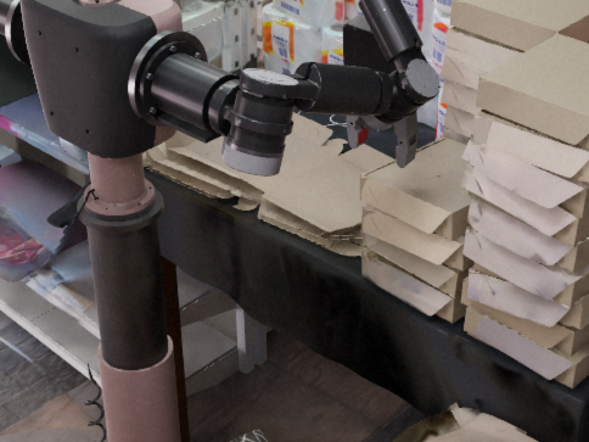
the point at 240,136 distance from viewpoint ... 1.89 m.
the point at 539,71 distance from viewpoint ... 2.04 m.
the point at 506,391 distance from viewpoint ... 2.25 m.
